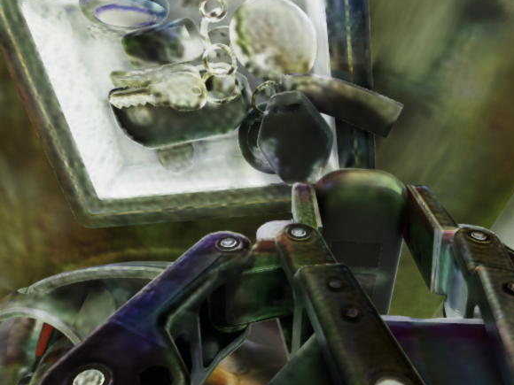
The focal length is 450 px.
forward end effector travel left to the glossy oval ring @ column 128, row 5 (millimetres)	40
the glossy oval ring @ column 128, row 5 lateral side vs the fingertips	left
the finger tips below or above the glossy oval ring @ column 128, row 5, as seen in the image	below
